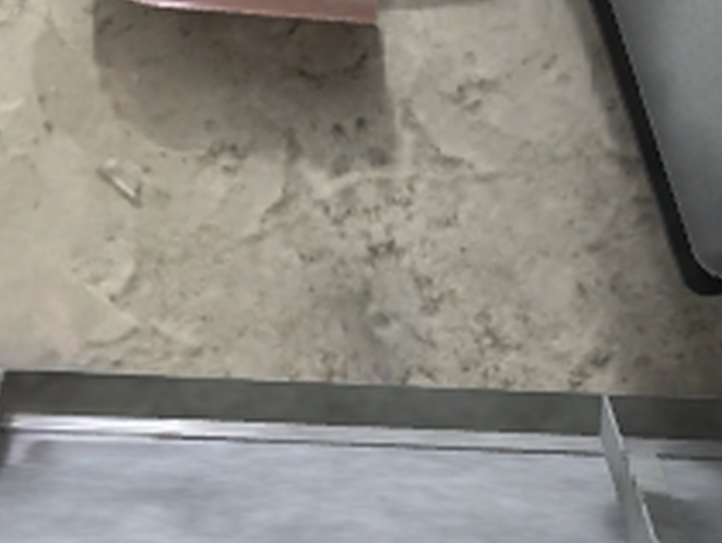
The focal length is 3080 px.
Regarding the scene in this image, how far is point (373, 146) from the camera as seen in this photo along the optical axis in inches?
115.42

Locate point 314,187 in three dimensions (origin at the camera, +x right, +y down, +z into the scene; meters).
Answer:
(-0.044, -0.080, 2.927)

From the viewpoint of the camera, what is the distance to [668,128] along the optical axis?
275.4 centimetres

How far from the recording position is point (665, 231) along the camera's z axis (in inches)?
112.27

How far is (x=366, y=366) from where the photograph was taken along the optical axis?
114.88 inches

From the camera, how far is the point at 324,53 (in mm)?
2936

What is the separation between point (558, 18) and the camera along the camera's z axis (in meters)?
2.947

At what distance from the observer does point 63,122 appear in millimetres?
2921

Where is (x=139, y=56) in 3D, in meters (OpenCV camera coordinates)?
(-0.211, -0.205, 2.928)

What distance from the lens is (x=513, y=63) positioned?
2942mm

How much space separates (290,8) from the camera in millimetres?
2903

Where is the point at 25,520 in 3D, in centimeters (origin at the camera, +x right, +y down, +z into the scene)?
(-28.6, 21.3, 262.8)
